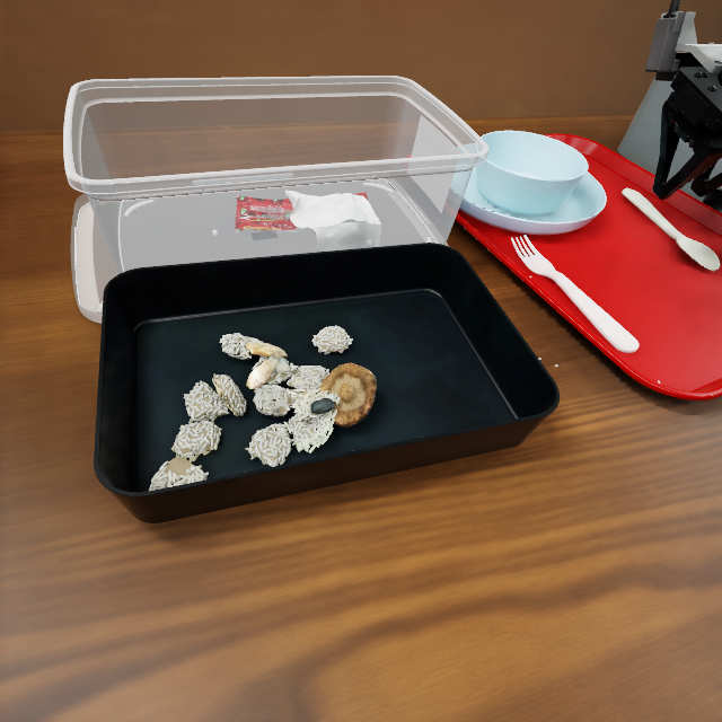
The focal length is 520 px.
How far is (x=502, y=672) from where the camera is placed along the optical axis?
0.250m

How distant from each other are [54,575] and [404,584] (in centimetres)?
17.9

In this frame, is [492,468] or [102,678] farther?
[492,468]

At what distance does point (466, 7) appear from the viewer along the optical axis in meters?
0.654

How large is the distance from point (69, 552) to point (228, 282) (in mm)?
208

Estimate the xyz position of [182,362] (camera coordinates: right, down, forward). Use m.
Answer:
(-0.127, 0.001, 0.365)

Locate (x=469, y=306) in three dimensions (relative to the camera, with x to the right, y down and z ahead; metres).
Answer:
(0.086, -0.043, 0.409)

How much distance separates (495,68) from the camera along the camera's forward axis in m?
0.721

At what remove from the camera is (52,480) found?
0.298 metres

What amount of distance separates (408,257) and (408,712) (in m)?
0.313

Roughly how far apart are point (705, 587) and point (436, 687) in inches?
6.61

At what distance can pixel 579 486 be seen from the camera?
12.97 inches

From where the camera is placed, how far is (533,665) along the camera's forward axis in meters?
0.254

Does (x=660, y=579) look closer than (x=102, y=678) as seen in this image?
No

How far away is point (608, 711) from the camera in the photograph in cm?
24.3

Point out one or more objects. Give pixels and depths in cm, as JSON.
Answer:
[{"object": "light blue bowl", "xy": [517, 183], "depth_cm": 51.7}, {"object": "white spoon", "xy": [686, 244], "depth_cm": 54.1}, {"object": "white rice", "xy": [196, 434], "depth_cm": 31.3}, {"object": "white fork", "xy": [590, 311], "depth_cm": 44.1}]

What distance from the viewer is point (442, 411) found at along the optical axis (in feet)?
1.174

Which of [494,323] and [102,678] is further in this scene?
[494,323]
